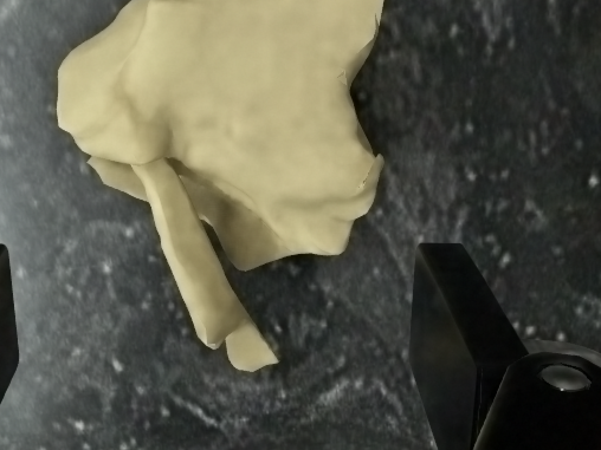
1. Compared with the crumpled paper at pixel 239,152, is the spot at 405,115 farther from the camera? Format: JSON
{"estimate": true}
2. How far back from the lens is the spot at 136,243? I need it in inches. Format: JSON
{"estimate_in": 8.5}
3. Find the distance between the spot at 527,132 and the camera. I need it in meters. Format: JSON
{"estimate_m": 0.210}
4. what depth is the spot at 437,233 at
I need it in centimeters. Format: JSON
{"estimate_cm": 21.8}
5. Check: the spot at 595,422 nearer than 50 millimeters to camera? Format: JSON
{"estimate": false}
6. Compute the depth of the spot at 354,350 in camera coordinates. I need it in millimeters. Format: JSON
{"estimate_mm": 230}
